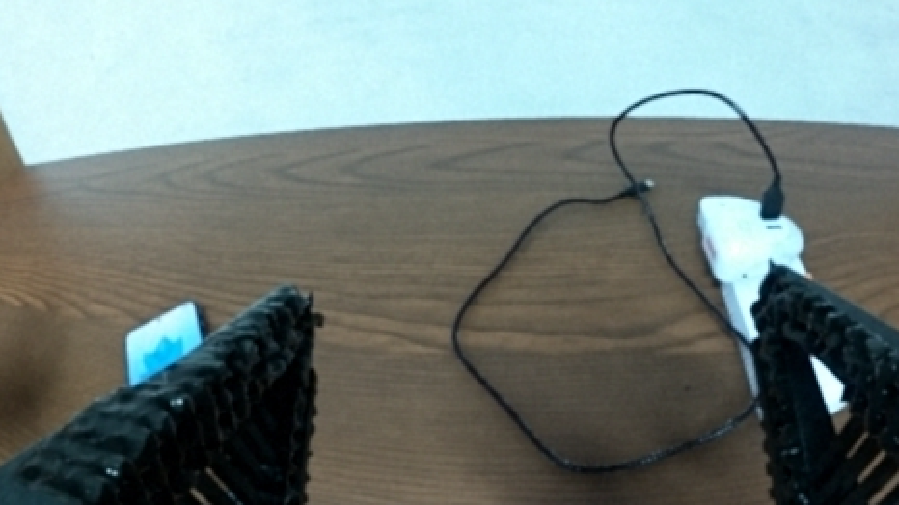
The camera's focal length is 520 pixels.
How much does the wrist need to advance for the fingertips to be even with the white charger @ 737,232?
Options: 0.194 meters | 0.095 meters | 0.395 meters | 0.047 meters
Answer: 0.194 meters
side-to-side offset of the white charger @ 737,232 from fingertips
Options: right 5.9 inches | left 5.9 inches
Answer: right 5.9 inches
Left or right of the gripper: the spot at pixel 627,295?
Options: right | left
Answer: right
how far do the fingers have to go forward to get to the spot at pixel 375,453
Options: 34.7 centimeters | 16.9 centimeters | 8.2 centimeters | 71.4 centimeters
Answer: 8.2 centimeters
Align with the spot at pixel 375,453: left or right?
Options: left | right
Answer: left
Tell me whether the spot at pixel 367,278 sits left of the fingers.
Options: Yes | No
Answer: Yes
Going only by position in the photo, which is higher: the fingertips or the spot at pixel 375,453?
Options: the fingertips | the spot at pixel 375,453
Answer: the fingertips
